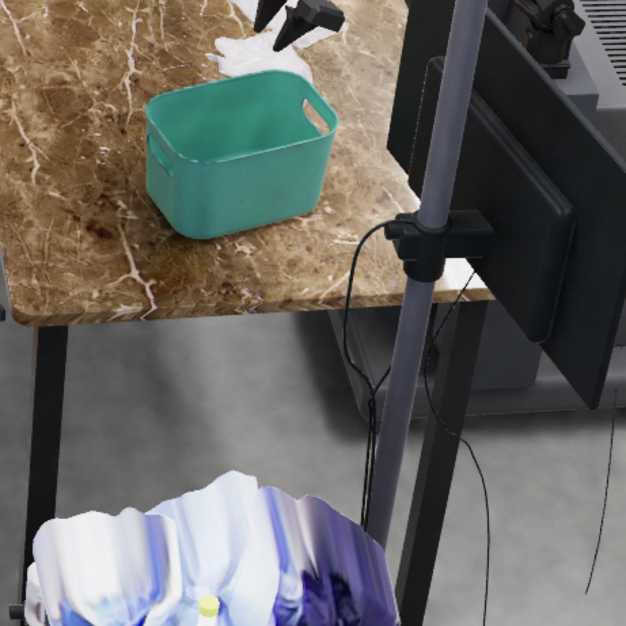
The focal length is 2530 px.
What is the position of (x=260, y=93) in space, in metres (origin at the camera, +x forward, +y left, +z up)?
(3.515, 0.074, 0.307)

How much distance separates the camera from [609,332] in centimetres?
285.1

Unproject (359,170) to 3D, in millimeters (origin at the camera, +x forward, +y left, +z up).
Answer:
(3592, -66, 203)

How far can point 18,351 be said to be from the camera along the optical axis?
432.7 cm

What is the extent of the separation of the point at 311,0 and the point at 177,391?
1.104m

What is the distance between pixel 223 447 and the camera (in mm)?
4204

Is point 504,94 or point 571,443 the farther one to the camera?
point 571,443

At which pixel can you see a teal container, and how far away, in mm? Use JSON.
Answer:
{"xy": [232, 143], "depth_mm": 3549}

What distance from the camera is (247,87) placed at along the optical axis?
11.475ft

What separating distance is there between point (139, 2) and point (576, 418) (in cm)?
109.6

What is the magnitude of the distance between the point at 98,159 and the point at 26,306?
33.7cm

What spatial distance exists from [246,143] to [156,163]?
7.75 inches

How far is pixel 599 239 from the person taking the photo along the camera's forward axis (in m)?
2.827

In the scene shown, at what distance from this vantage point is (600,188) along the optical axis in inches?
110.28

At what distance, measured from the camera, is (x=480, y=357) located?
13.531 feet

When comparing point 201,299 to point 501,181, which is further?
point 201,299

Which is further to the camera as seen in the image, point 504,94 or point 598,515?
point 598,515

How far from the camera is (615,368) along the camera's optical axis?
425.5 cm
